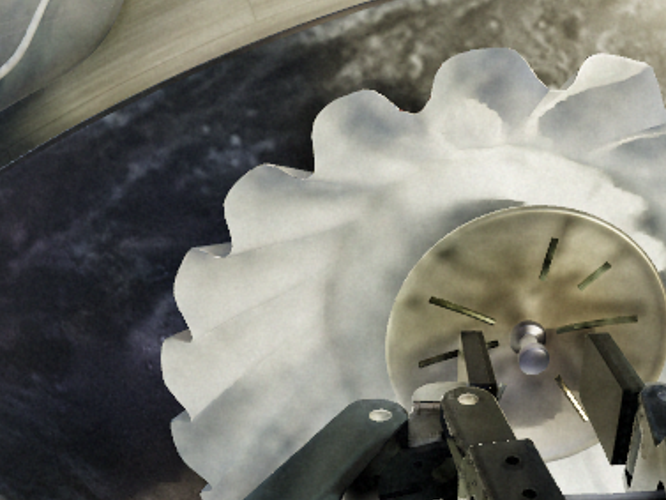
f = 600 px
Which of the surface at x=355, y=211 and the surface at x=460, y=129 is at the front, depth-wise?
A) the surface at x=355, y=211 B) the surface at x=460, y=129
B
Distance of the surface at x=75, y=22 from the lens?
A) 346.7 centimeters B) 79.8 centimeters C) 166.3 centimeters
B
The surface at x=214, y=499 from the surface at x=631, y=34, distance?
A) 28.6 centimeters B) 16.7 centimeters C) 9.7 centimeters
B
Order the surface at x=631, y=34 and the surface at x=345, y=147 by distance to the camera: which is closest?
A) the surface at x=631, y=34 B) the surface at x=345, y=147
B
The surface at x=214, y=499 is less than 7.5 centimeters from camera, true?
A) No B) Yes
A
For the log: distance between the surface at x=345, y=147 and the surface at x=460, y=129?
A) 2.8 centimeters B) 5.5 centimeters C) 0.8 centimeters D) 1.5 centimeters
A
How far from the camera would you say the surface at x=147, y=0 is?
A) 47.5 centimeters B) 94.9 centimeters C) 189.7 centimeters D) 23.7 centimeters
B
